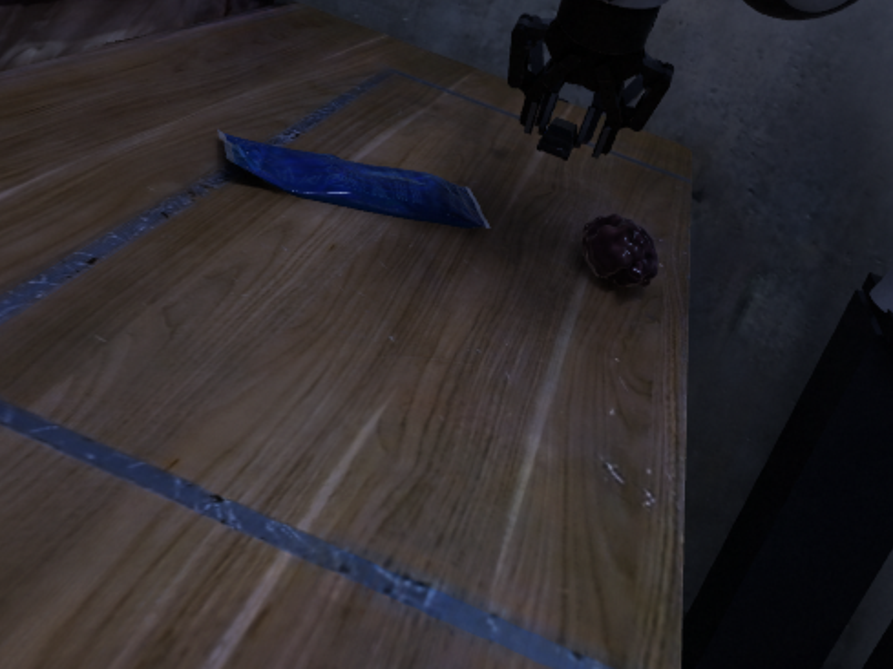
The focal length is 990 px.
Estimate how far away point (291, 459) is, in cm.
59.1
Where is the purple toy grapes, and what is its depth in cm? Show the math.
Position in the image: (621, 254)
Edges: (582, 250), (655, 250)
Apparent size = 655 - 582 = 73 px
Physical size ≈ 7.3 cm
Depth = focal length · physical size / apparent size = 990 · 7.3 / 73 = 99.0 cm
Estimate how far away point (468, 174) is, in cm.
117.8
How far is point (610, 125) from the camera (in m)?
0.837
